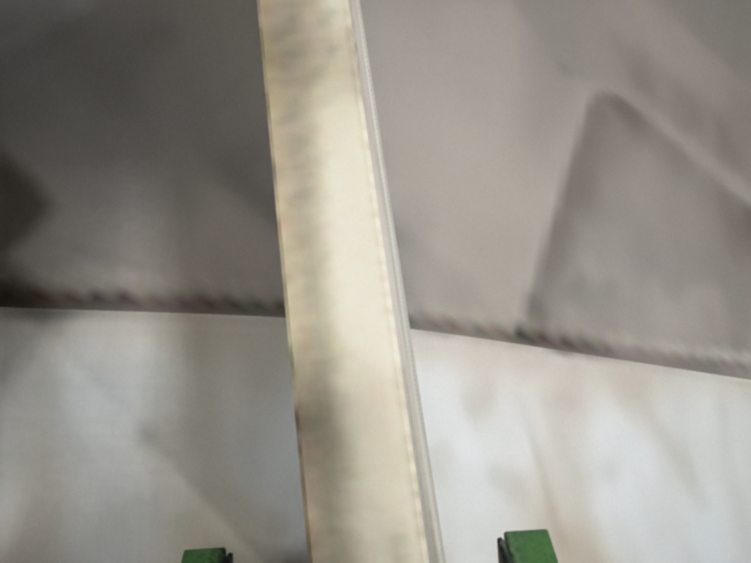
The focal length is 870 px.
Relative to where the gripper currently aims, the spot at pixel (307, 72) lies 1.0 centimetres to the left and 8.5 centimetres up.
The forward offset of the spot at pixel (361, 269) from the gripper's fingertips along the gripper's pointing direction is 0.8 centimetres.
In its own frame, the gripper should go toward the spot at pixel (351, 83) by 0.2 centimetres to the left and 8.4 centimetres up.
The along-axis distance from the fingertips to the spot at pixel (307, 72) works out to 3.5 centimetres.
Depth-wise, along the approach, the spot at pixel (351, 83) lies in front of the fingers by 3.3 centimetres.
